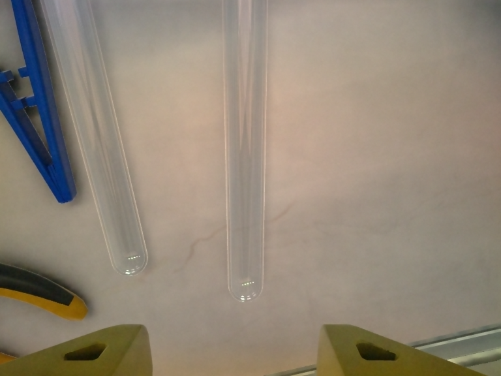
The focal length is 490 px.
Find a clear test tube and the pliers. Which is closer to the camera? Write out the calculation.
Clear test tube: pixel (250, 45), depth ~ 14.2 cm
Pliers: pixel (16, 285), depth ~ 17.6 cm
Compare the depths: 14.2 < 17.6
Answer: clear test tube
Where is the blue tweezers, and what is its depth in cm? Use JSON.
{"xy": [14, 107], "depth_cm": 15.5}
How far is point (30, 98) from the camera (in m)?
0.154
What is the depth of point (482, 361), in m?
0.231
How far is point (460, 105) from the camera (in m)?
0.163
